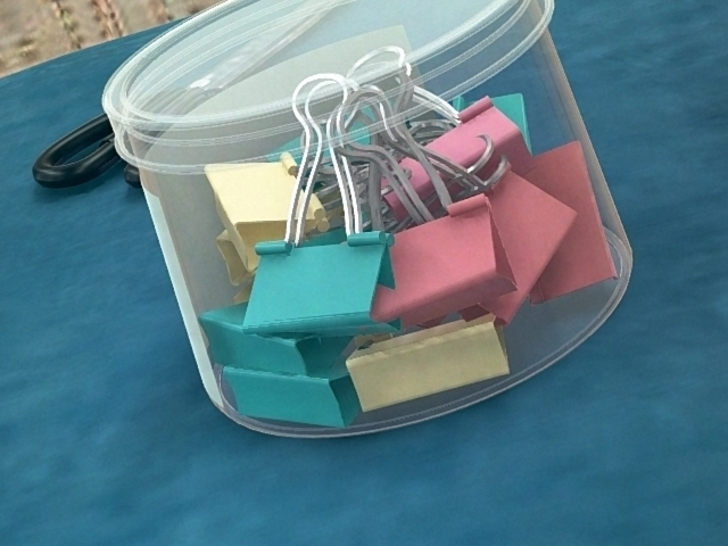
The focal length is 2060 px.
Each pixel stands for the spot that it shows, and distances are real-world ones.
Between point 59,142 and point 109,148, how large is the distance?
2.7 centimetres

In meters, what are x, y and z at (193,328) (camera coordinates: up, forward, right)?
(-0.012, 0.450, -0.037)

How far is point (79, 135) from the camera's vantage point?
0.667 metres

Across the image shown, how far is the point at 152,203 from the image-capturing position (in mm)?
441

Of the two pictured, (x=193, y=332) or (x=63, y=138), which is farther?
(x=63, y=138)

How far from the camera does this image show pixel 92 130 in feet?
2.200

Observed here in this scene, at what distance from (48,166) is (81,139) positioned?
2.7cm

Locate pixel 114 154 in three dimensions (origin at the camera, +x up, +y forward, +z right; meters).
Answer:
(0.037, 0.644, -0.078)

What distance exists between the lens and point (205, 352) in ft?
1.475

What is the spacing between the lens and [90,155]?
641 millimetres

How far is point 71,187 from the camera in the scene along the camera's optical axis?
64.0cm

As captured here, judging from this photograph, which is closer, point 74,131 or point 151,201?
point 151,201

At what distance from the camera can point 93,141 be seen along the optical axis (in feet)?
2.203

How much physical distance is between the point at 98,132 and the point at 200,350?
0.234m

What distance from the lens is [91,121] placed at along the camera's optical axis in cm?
67.3

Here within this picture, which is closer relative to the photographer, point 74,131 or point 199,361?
point 199,361
